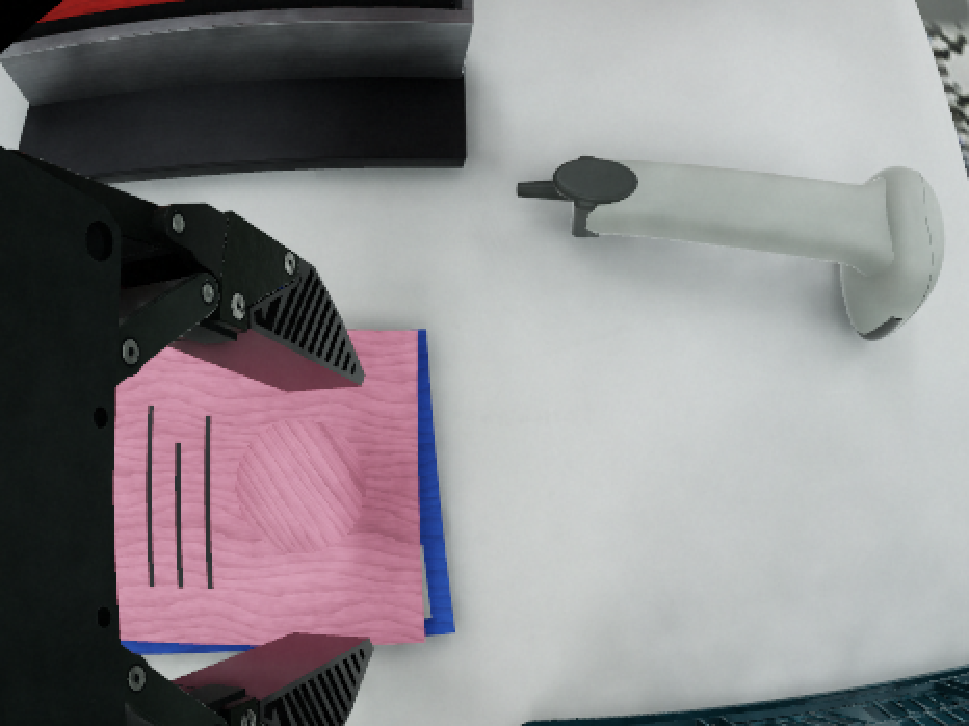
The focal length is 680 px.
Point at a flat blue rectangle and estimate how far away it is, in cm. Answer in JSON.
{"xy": [433, 595], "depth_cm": 24.5}
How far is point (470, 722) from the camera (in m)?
0.25
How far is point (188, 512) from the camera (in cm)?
21.8
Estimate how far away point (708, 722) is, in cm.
26.2
